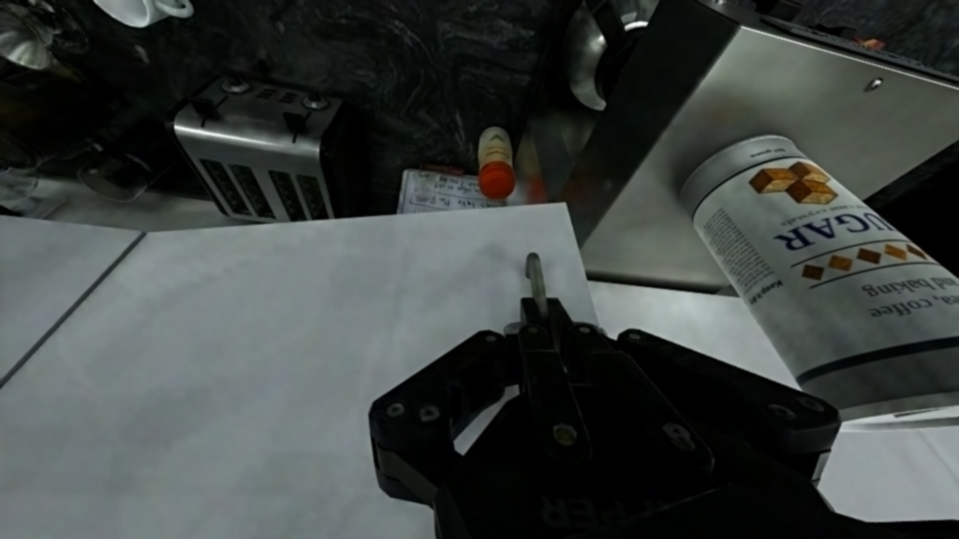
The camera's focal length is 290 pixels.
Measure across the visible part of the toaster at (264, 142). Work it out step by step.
Physical size ≈ 27.7 cm
Endpoints: (255, 220), (272, 84)
Size in pixels = sqrt((272 - 255)^2 + (220 - 84)^2) = 137 px
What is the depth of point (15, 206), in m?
0.596
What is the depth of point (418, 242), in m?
0.236
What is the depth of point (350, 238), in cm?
24.7
